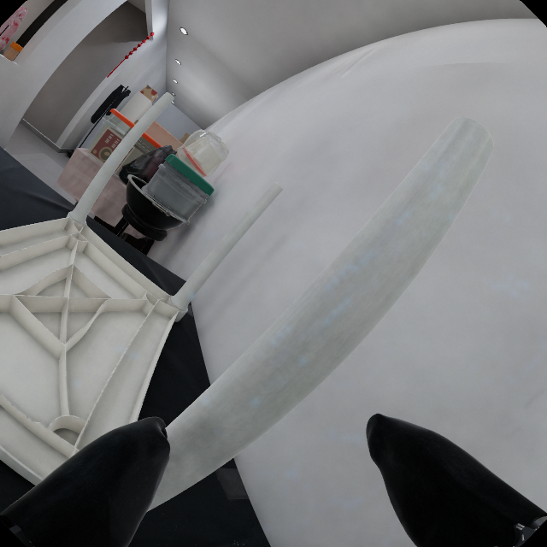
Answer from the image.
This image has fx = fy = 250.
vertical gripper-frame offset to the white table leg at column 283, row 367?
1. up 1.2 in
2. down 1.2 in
1
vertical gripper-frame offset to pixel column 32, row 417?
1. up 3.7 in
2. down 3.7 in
2
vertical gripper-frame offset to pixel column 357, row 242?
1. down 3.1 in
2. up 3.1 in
2
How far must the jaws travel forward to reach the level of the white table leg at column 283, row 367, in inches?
0.3 in
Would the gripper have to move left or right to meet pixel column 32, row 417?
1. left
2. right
1
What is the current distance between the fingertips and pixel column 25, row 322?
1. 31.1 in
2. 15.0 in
2
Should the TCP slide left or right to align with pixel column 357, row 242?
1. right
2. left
1
